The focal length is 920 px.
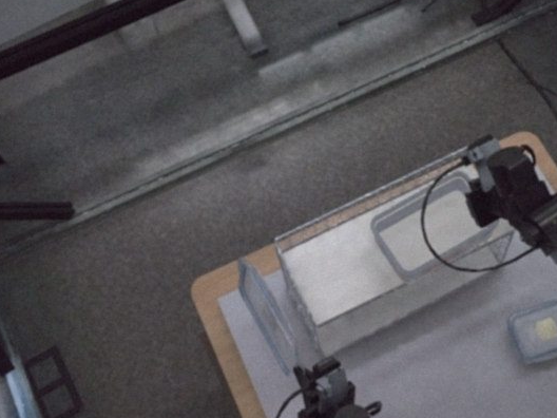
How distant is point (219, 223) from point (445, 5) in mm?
951

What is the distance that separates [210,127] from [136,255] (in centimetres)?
43.4

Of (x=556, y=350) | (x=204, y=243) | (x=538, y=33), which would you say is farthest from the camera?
(x=538, y=33)

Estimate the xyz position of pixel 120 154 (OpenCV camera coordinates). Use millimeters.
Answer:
(-453, -156, 2656)

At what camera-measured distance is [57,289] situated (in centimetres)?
251.0

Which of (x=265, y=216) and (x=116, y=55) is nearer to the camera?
(x=265, y=216)

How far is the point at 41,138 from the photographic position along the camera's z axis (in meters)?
2.703

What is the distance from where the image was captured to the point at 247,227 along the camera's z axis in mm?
2528

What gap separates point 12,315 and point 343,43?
4.001ft

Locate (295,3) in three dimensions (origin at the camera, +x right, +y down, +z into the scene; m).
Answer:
(0.053, -0.626, 2.806)

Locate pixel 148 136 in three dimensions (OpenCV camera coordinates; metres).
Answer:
(-0.377, -0.209, 2.671)

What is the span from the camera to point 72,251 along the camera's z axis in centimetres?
255.0

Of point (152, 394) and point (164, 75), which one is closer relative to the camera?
point (152, 394)

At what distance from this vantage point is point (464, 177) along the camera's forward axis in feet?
5.196

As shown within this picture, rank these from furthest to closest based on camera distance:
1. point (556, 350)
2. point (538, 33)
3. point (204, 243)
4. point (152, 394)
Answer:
point (538, 33) > point (204, 243) > point (152, 394) > point (556, 350)

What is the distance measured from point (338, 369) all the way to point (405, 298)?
1.175 ft

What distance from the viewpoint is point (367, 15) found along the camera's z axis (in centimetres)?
275.5

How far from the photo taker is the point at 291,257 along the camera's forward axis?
1634mm

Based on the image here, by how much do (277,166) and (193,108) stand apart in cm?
31.8

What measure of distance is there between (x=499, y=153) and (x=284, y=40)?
4.830 ft

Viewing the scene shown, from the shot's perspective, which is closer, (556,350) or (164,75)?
(556,350)

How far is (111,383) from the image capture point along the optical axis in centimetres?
239.1

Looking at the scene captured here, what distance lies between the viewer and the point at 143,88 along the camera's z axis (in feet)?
8.983
